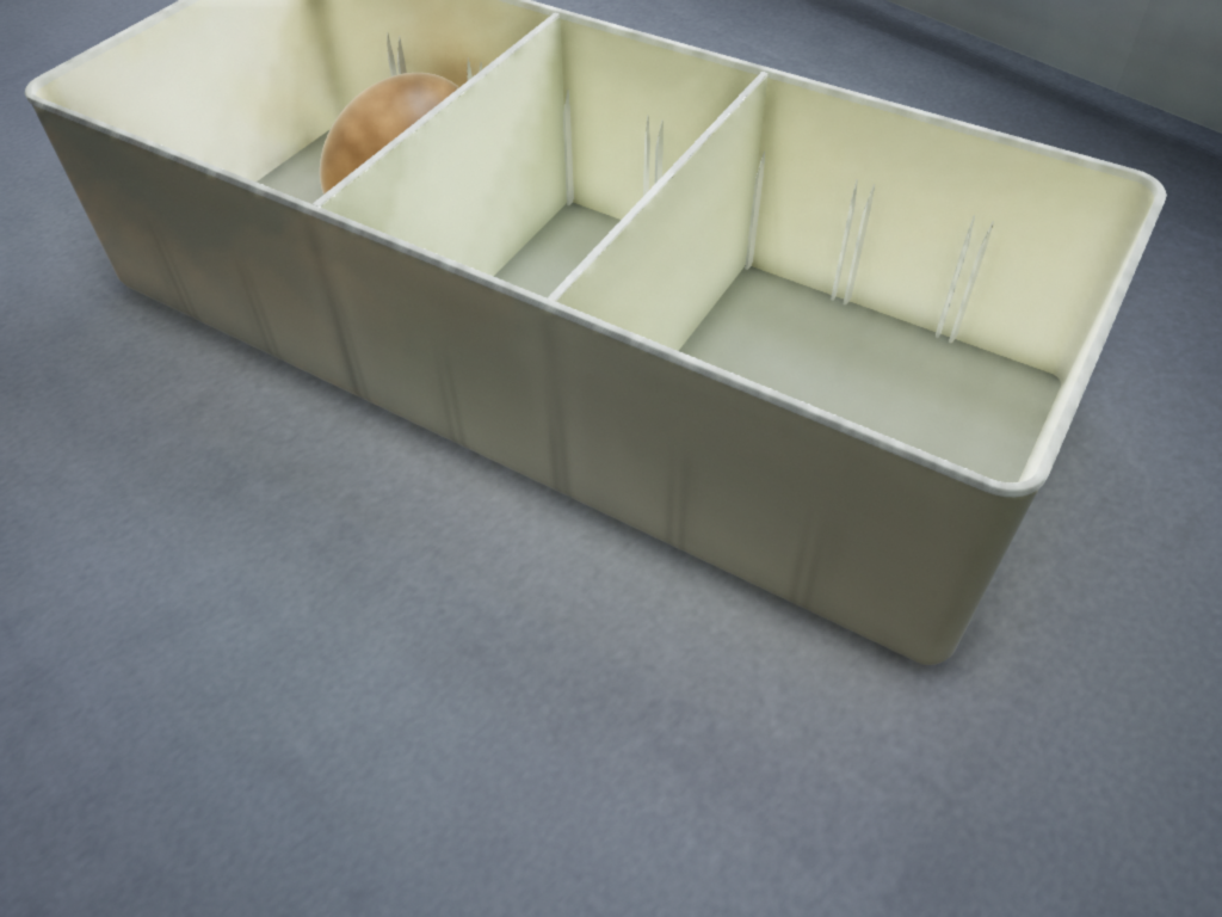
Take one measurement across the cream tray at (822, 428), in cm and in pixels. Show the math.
Actual size ≈ 30.3 cm
Opposite edges: (167, 7), (1065, 433)
Size in the image = √((1065 - 167)² + (433 - 7)²) = 994 px
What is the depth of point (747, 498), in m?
0.232
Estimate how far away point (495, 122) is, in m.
0.302
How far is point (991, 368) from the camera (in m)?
0.305
